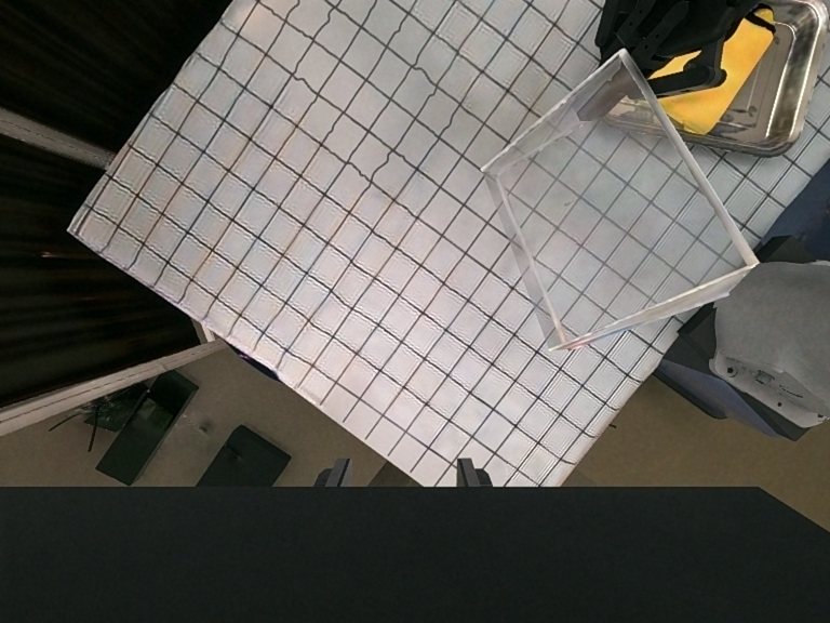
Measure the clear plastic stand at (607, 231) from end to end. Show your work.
Actual span ≈ 19.9 cm
Edges: (538, 119), (662, 318)
Apparent span = √((662 - 538)² + (318 - 119)²) = 234 px
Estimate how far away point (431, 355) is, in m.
0.54
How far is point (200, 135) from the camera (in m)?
0.51
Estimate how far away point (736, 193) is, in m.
0.51
